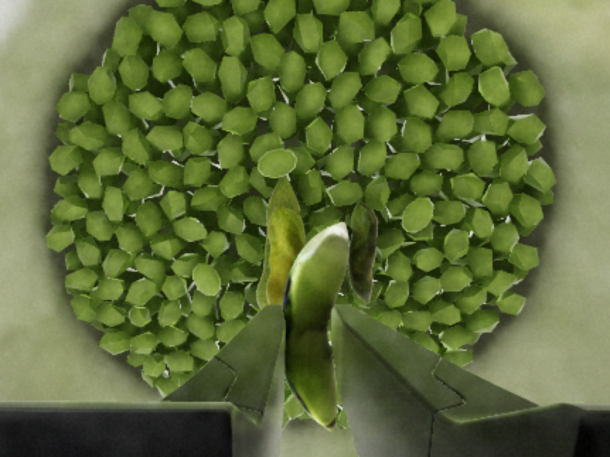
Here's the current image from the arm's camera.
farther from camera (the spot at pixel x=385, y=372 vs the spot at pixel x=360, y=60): spot at pixel x=360, y=60
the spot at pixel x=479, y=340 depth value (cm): 19.9
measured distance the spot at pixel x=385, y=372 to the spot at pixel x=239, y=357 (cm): 2.4
